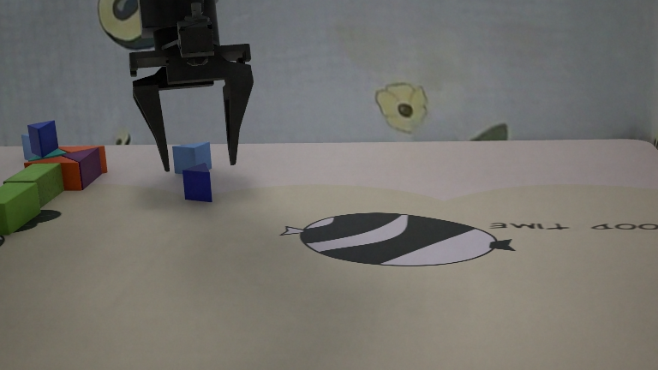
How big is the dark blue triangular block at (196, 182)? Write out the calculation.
Real size ≈ 3.3 cm
Endpoints: (195, 165), (198, 201)
Size in pixels = √((198 − 195)² + (201 − 165)²) = 36 px
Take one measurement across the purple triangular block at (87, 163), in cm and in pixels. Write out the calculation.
Real size ≈ 3.1 cm
Endpoints: (79, 151), (96, 178)
Size in pixels = √((96 − 79)² + (178 − 151)²) = 32 px
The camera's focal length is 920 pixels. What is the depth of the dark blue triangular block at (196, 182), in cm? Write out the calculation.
Depth = focal length × real size / size in pixels = 920 × 3.3 / 36 = 84.3 cm
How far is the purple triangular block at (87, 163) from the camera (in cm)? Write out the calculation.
Depth = focal length × real size / size in pixels = 920 × 3.1 / 32 = 89.1 cm
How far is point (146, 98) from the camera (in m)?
0.768
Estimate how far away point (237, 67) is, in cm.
78.4
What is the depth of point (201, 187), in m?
0.810
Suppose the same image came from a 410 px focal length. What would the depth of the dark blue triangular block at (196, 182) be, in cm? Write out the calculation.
Depth = focal length × real size / size in pixels = 410 × 3.3 / 36 = 37.6 cm
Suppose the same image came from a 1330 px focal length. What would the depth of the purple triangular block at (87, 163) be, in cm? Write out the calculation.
Depth = focal length × real size / size in pixels = 1330 × 3.1 / 32 = 128.8 cm
